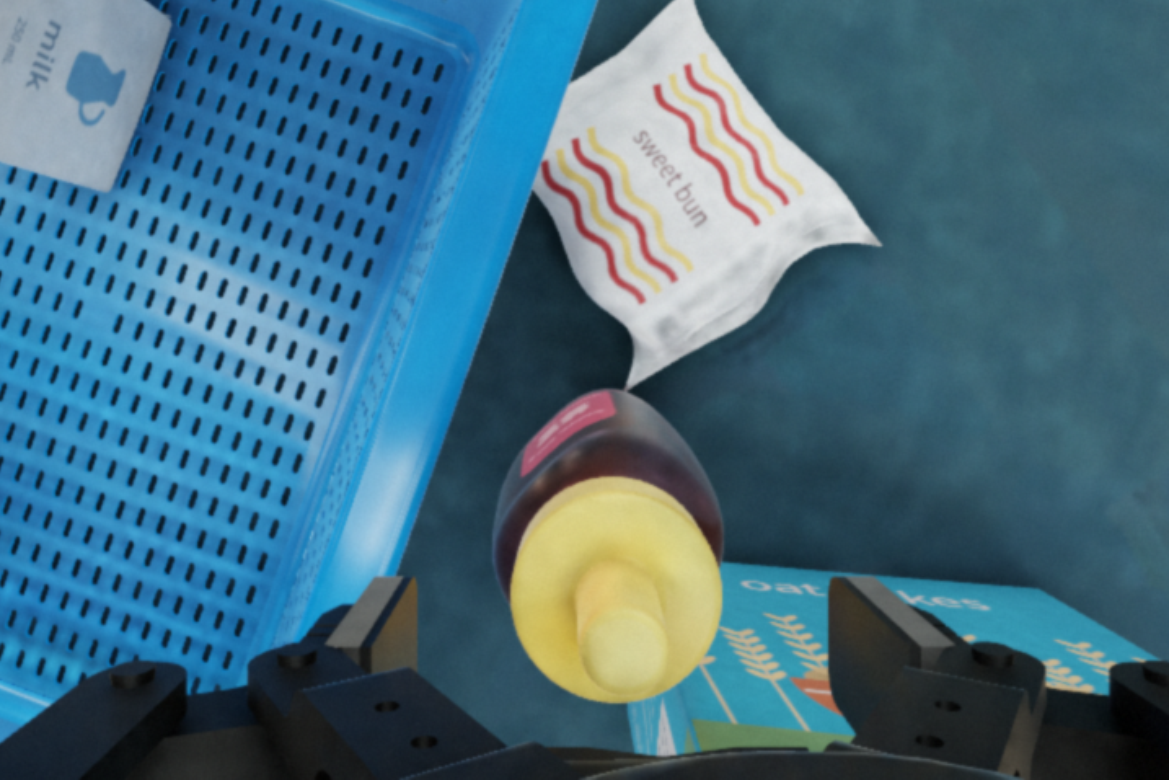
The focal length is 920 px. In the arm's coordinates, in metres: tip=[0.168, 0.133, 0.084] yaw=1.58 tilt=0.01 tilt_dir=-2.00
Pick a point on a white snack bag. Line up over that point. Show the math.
White snack bag: pixel (641, 147)
Going straight down, the gripper lands at: (618, 608)
Gap right in the image: about 0.013 m
Gap up in the image: about 0.109 m
Image right, in the arm's axes = (cos(yaw), sin(yaw)) = (cos(1.58), sin(1.58)) = (-0.009, 1.000)
Image up, in the arm's axes = (-sin(yaw), cos(yaw)) = (-1.000, -0.009)
Move = gap right * image right + gap up * image up = 0.013 * (-0.009, 1.000) + 0.109 * (-1.000, -0.009) = (-0.109, 0.012) m
Target = tip + move = (0.168, 0.133) + (-0.109, 0.012) = (0.059, 0.145) m
Length of the move = sqrt((-0.109)^2 + 0.012^2) = 0.110 m
Lined up to begin with (within 0.02 m)? 0.110 >= 0.02, so no
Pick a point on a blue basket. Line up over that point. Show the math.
Blue basket: pixel (346, 501)
Going straight down, the gripper lands at: (618, 608)
Gap right in the image: about -0.063 m
Gap up in the image: about 0.012 m
Image right, in the arm's axes = (cos(yaw), sin(yaw)) = (cos(1.58), sin(1.58)) = (-0.009, 1.000)
Image up, in the arm's axes = (-sin(yaw), cos(yaw)) = (-1.000, -0.009)
Move = gap right * image right + gap up * image up = -0.063 * (-0.009, 1.000) + 0.012 * (-1.000, -0.009) = (-0.011, -0.063) m
Target = tip + move = (0.168, 0.133) + (-0.011, -0.063) = (0.157, 0.070) m
Length of the move = sqrt((-0.011)^2 + (-0.063)^2) = 0.064 m
Lined up to begin with (within 0.02 m)? 0.064 >= 0.02, so no
